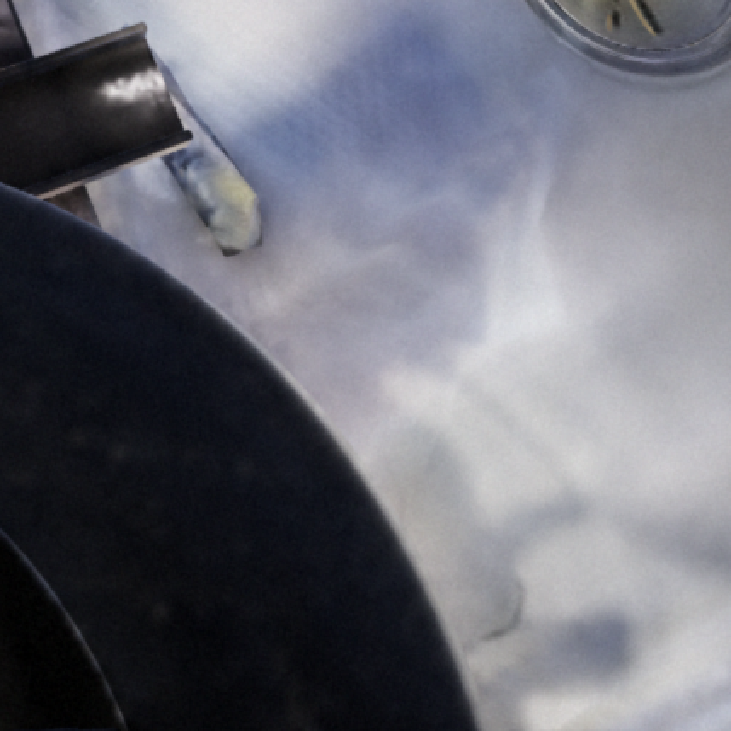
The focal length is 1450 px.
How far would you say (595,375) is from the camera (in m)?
0.515

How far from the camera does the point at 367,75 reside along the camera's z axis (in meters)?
0.507

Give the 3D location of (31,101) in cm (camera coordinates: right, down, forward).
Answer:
(-7.5, -5.9, 32.0)

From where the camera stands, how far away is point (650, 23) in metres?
0.563

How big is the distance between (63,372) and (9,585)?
0.013m

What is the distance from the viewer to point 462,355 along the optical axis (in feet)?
1.649

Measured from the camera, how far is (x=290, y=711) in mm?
69

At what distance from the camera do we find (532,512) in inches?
19.76

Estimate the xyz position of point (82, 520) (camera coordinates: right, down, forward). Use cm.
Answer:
(-1.4, 0.7, 7.1)

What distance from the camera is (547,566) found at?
501mm

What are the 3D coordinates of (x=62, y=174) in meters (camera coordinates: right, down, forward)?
(-0.068, -0.043, 0.320)

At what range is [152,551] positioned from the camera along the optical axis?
0.231 feet

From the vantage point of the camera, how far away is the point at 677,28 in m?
0.561
